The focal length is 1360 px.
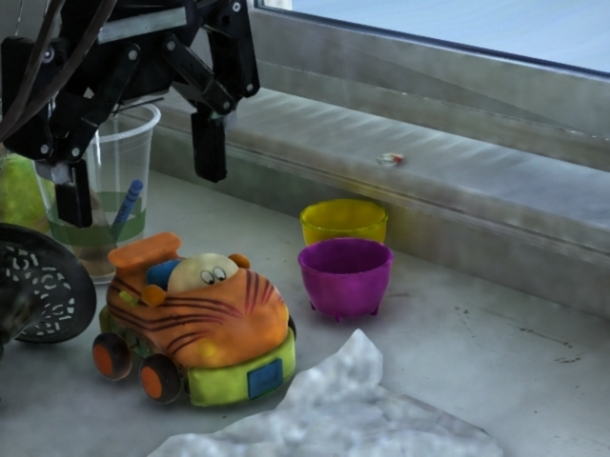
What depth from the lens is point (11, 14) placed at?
1.225 meters

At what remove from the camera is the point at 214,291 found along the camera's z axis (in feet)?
2.460

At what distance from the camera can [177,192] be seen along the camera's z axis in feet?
3.489

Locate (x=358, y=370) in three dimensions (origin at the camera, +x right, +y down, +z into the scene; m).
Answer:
(0.030, 0.079, 0.754)

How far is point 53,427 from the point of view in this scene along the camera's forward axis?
73.5cm

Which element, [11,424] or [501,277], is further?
[501,277]

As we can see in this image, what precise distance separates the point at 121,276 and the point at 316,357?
124mm

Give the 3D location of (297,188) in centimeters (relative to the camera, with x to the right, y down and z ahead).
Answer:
(-0.5, -2.9, 99.3)

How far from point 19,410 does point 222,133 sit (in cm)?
19.1

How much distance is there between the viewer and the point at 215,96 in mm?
743

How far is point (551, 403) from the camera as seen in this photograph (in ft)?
2.418

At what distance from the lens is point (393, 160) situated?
885 mm

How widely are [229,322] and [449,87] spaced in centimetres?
28.2

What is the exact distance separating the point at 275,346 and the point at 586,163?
0.249 meters

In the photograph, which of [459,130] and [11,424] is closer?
[11,424]

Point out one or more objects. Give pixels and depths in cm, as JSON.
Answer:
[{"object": "small oval scrap", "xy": [392, 159], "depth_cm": 88.6}, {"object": "orange toy car", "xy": [231, 322], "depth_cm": 74.1}, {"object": "dark metal candle holder", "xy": [14, 299], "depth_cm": 77.3}, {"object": "purple cup", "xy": [355, 278], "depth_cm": 81.9}]

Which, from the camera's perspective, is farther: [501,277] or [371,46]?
[371,46]

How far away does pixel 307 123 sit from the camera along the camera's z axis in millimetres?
975
